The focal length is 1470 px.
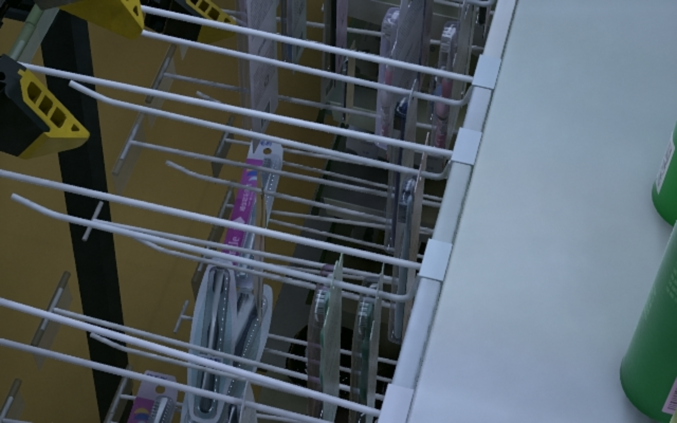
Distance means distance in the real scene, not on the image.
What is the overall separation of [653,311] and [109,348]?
145.1 cm

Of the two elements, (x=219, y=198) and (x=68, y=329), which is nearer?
(x=68, y=329)

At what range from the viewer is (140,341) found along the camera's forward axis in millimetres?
923

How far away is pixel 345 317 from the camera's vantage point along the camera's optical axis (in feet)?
8.05

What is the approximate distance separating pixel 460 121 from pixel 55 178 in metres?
1.13

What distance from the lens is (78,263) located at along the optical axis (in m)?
2.02

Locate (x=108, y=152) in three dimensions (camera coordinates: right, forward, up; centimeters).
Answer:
(-43.8, 279.0, 11.2)

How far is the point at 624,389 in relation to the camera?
2.926 feet

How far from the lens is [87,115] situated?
1778 mm

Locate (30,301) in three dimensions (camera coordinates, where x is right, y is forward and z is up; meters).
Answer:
(-0.541, 2.573, -0.159)

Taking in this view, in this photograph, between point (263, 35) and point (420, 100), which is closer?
point (263, 35)

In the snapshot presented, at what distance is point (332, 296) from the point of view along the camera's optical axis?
1011 mm

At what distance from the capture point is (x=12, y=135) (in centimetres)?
87.2

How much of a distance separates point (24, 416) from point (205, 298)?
0.87 meters

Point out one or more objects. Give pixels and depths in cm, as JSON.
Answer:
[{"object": "hanging pack", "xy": [406, 242], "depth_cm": 110.3}]

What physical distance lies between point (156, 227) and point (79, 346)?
283 millimetres

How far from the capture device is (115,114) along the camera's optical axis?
9.349ft

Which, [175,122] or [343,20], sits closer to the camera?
[343,20]
